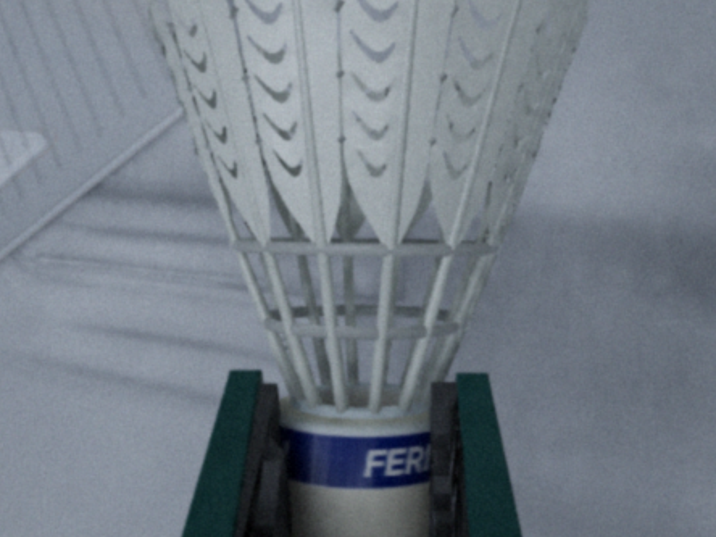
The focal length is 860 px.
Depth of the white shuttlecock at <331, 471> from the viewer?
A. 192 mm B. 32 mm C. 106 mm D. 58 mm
C.
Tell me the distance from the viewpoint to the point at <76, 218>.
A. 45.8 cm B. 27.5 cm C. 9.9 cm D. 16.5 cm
B.
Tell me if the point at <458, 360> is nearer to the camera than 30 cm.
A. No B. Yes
B.
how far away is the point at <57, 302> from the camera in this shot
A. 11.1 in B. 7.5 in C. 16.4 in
A.
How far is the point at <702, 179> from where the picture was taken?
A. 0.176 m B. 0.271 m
A.
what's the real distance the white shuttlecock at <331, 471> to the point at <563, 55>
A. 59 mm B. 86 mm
A.
